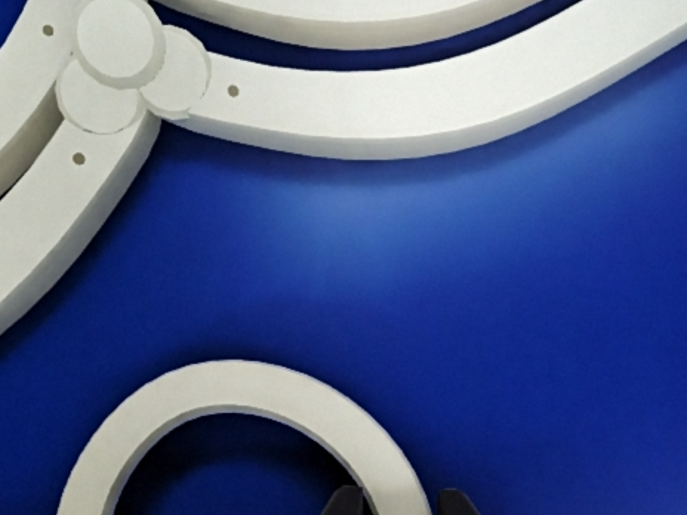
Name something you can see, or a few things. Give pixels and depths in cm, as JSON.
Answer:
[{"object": "beige hanger hook", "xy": [86, 493], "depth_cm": 10.3}]

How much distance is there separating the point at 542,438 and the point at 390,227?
4.0 cm

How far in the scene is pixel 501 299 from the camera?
0.125 metres

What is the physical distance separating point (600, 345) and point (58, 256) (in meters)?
0.082

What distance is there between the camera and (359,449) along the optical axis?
104 mm

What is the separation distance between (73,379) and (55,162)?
0.033m

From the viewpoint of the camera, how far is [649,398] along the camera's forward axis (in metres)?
0.120

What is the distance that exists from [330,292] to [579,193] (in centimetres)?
4.2

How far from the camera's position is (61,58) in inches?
4.96

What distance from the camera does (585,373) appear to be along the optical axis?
122 mm

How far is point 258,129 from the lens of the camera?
12.3 cm

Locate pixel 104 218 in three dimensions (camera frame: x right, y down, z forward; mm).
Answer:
(-37, -6, 127)

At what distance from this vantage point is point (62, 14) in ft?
0.419

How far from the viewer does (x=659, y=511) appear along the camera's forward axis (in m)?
0.117

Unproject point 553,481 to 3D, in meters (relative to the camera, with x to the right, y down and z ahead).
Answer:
(0.031, 0.033, 0.118)
